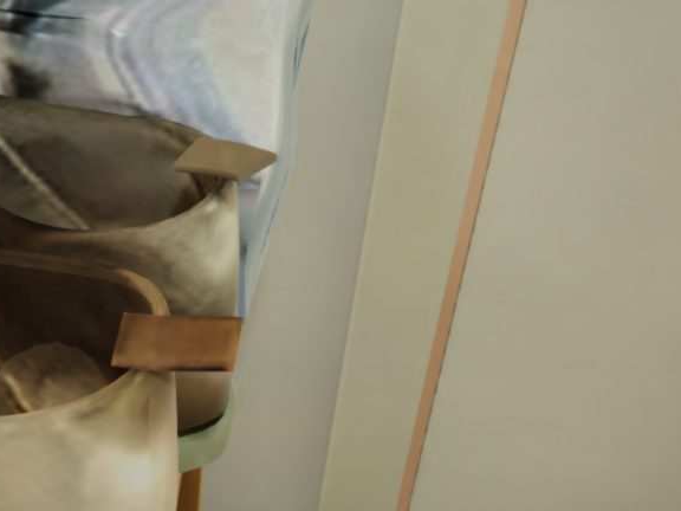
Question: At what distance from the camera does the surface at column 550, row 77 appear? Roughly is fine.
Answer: around 83 cm

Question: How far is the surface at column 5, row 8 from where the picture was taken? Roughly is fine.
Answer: around 52 cm

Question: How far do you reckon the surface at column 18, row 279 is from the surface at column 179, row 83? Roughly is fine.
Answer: around 9 cm

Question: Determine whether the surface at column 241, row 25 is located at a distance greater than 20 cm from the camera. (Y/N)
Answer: Y

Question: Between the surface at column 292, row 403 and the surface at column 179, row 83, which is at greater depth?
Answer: the surface at column 292, row 403

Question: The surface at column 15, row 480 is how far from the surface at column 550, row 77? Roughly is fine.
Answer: around 44 cm

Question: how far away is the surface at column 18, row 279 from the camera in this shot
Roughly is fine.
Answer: around 50 cm

